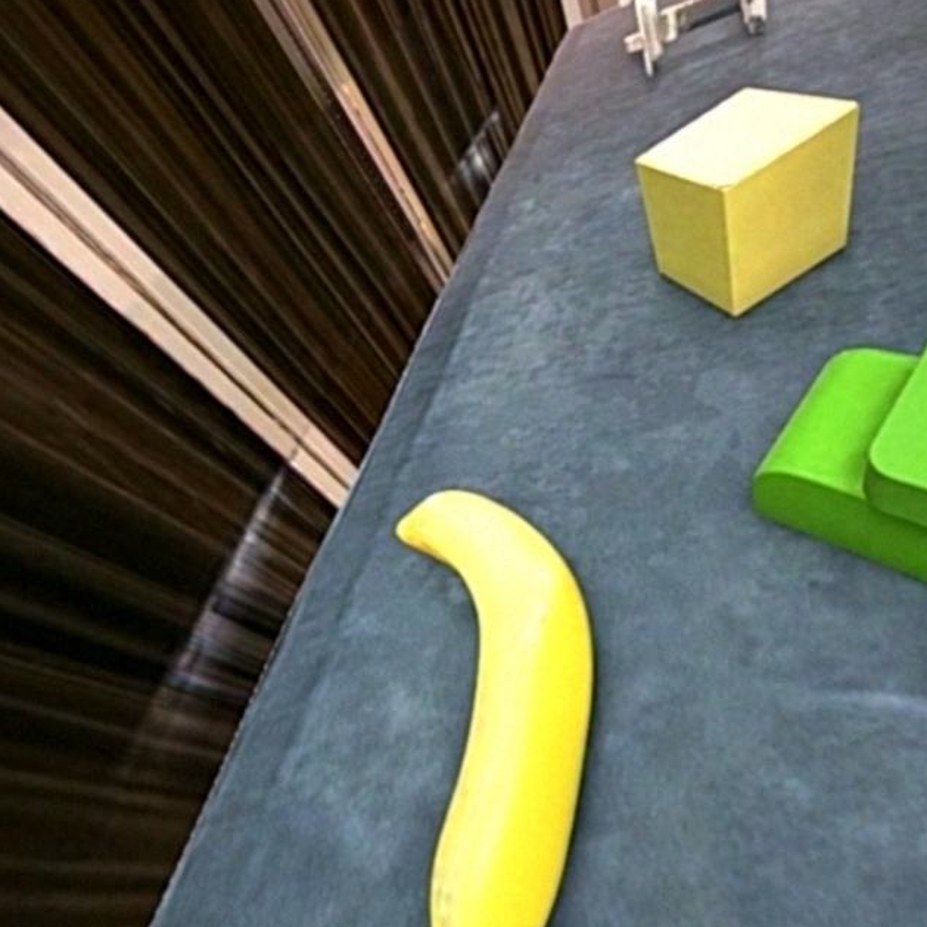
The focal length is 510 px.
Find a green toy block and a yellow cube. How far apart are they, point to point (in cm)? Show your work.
Green toy block: pixel (895, 441), depth ≈ 14.2 cm
Yellow cube: pixel (724, 220), depth ≈ 22.9 cm
Difference across the image ≈ 10.5 cm
Depth difference = 22.9 - 14.2 = 8.7 cm
Distance = sqrt(difference across the image^2 + depth difference^2) = sqrt(10.5^2 + 8.7^2) = 13.6 cm
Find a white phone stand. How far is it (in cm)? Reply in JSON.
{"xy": [705, 14], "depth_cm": 46.7}
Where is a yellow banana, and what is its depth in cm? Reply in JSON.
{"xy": [537, 740], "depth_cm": 15.1}
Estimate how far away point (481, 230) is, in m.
0.457
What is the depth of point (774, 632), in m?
0.175
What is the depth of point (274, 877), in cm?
19.1
